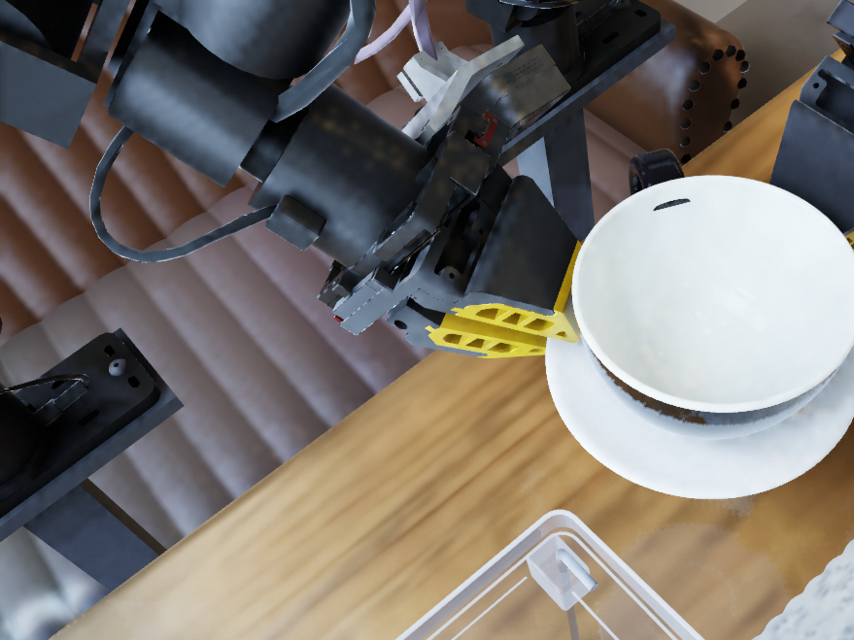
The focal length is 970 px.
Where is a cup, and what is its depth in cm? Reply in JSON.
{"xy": [725, 289], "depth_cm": 40.9}
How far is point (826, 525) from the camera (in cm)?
51.8
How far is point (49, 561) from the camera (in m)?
0.977
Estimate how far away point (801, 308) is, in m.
0.389
